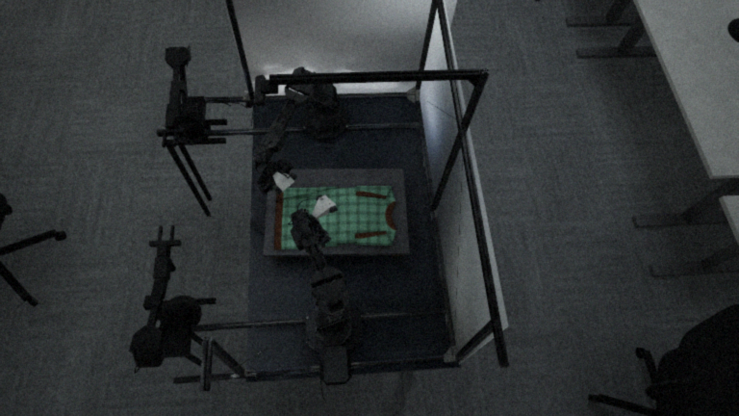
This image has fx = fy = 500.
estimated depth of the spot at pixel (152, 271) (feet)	8.8
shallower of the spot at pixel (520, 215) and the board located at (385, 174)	board located at (385, 174)
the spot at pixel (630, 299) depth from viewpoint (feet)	8.9
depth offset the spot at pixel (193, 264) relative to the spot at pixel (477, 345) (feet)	3.9
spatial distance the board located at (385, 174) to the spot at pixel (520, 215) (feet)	4.0
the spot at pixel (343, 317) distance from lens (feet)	5.4
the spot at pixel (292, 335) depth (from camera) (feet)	6.0
